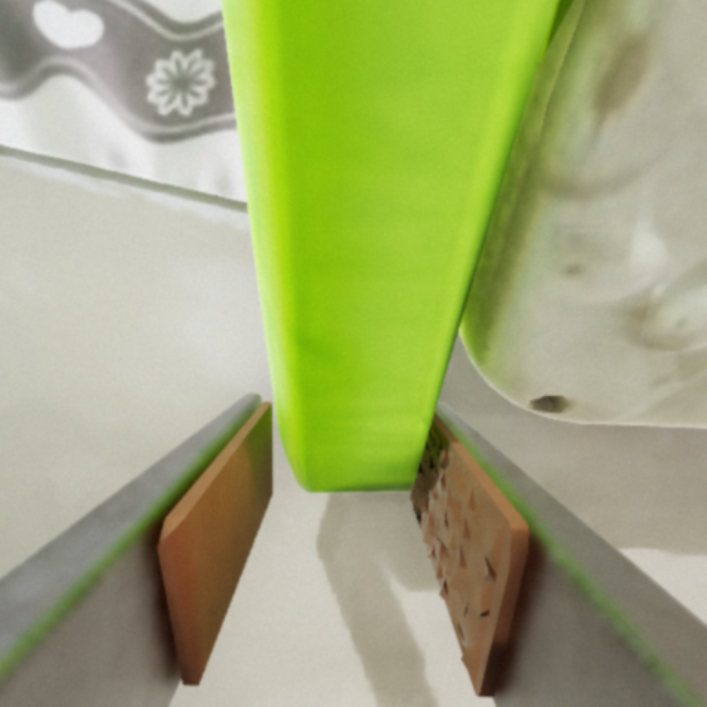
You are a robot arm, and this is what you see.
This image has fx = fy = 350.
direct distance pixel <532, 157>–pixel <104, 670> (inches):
2.7
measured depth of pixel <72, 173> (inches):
4.9
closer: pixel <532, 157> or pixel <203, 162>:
pixel <532, 157>
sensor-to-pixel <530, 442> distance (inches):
4.6
